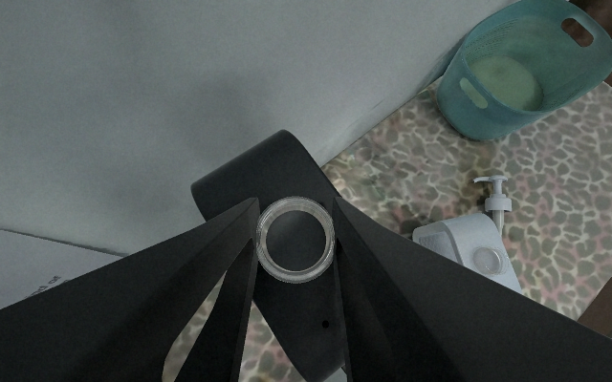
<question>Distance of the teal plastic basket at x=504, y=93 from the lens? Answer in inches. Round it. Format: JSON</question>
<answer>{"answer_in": 17}</answer>
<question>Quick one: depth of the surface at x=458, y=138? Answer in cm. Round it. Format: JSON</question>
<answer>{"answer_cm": 42}</answer>
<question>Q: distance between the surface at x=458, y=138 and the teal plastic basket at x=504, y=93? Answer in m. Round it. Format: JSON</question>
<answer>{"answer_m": 0.12}</answer>
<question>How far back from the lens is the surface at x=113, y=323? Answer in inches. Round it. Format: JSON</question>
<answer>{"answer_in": 1}</answer>
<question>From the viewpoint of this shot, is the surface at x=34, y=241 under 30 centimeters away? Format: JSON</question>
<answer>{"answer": true}</answer>
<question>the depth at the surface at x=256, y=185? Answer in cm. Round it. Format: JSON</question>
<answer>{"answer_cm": 11}</answer>
